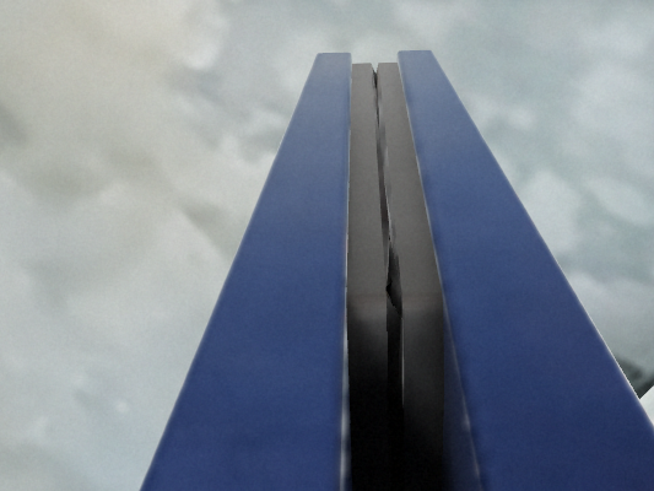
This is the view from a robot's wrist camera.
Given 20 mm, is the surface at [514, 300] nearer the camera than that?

no

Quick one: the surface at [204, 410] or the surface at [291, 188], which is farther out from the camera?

The surface at [291, 188], I'd say.

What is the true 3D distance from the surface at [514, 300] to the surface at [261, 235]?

approx 15 mm

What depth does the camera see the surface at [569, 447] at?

28 mm.

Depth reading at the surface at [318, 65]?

The depth is 80 mm.

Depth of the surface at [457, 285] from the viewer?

39 mm, roughly.

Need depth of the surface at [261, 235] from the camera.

Close to 45 mm.

